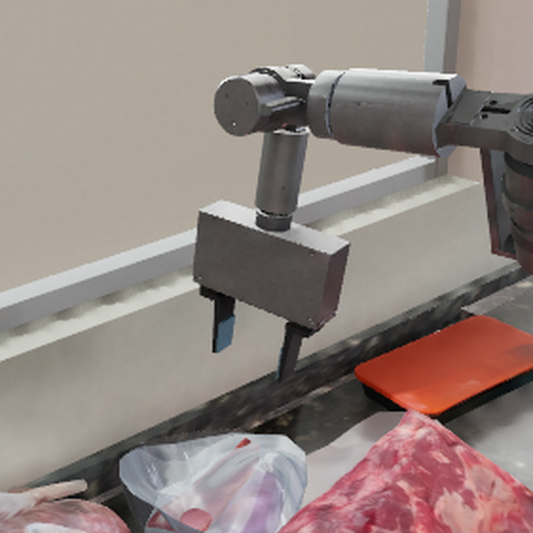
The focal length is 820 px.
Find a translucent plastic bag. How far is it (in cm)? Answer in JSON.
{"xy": [245, 511], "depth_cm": 88.0}
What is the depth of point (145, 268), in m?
1.03
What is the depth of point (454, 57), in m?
1.22
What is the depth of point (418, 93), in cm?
61.6
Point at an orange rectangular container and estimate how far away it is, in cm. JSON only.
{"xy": [526, 380], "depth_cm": 113.2}
